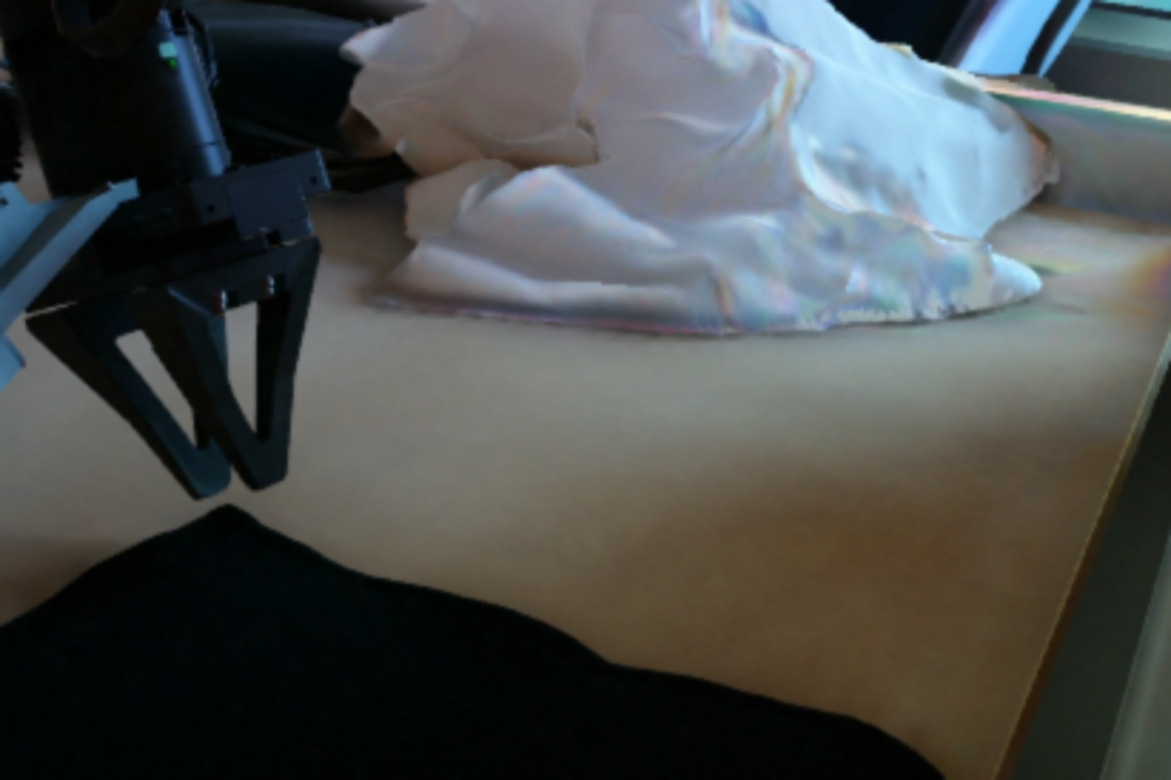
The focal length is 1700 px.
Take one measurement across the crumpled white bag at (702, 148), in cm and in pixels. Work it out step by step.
True size ≈ 43.6 cm
Opposite edges: (354, 148), (1054, 148)
Apparent size = 1054 - 354 = 700 px
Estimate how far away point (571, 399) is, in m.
0.715
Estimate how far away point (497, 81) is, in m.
0.919
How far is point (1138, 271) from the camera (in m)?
0.948
